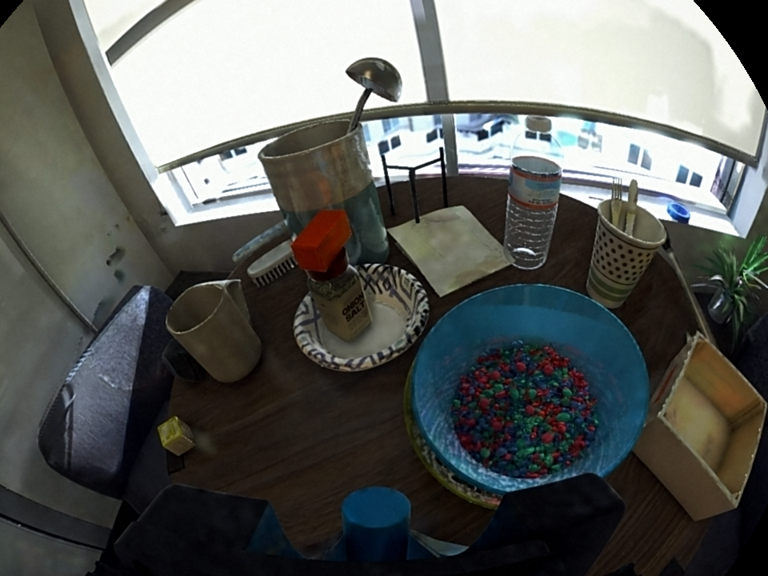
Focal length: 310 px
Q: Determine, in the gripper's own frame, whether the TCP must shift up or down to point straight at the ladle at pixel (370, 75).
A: Up
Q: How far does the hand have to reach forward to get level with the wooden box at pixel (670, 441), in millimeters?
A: Roughly 32 millimeters
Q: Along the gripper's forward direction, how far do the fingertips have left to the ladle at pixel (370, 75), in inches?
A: Roughly 6.7 inches
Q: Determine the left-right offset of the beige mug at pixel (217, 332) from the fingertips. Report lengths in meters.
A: Left 0.157 meters
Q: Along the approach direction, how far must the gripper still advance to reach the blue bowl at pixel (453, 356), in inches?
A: Roughly 5.6 inches
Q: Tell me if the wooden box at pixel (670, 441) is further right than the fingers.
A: Yes
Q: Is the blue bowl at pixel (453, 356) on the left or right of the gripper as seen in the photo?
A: Right
